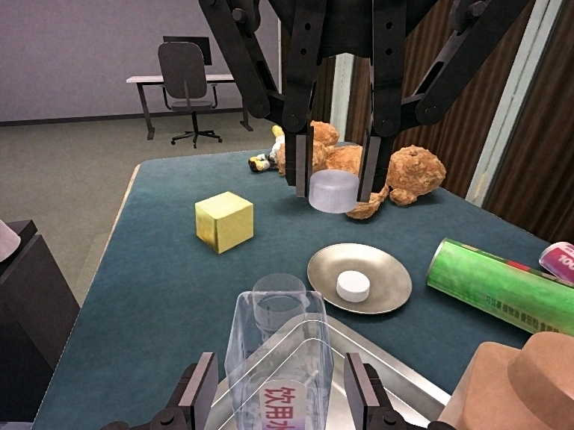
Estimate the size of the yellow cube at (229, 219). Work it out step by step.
Actual size ≈ 10.2 cm
Opposite edges: (196, 232), (253, 211)
Size in pixels = sqrt((253 - 196)^2 + (232 - 211)^2) = 61 px
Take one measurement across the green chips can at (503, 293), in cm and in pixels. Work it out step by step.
Actual size ≈ 6.2 cm
Opposite edges: (496, 316), (515, 262)
Size in pixels = sqrt((515 - 496)^2 + (316 - 262)^2) = 57 px
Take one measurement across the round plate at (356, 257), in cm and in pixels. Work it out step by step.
Actual size ≈ 13.2 cm
Opposite edges: (308, 264), (410, 293)
Size in pixels = sqrt((410 - 308)^2 + (293 - 264)^2) = 106 px
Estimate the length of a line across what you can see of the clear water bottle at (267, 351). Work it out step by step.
Actual size ≈ 4.6 cm
Opposite edges: (227, 351), (331, 351)
Size in pixels = 331 - 227 = 104 px
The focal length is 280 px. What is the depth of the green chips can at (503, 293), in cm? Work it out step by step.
Distance from the camera = focal length * actual size / size in pixels = 280 * 6.2 / 57 = 30.5 cm
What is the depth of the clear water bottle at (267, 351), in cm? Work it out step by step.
Distance from the camera = focal length * actual size / size in pixels = 280 * 4.6 / 104 = 12.4 cm
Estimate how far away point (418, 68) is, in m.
0.726
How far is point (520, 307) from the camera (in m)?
0.280
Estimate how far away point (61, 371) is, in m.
0.265
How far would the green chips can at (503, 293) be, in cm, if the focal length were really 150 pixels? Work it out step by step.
Distance from the camera = focal length * actual size / size in pixels = 150 * 6.2 / 57 = 16.3 cm
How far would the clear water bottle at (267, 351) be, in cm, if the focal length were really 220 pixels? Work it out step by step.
Distance from the camera = focal length * actual size / size in pixels = 220 * 4.6 / 104 = 9.7 cm
